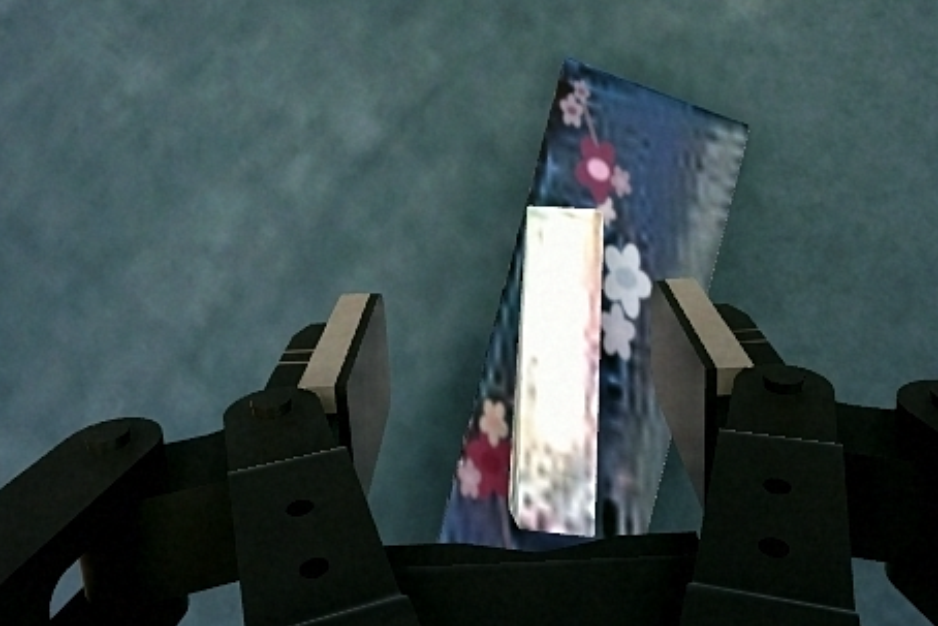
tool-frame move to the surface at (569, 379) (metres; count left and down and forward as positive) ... (-0.015, 0.037, 0.061)
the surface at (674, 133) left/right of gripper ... right
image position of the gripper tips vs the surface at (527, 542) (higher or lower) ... higher
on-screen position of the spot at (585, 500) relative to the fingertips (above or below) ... below
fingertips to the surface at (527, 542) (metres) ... 0.089
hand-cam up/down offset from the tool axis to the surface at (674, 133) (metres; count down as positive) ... -0.018
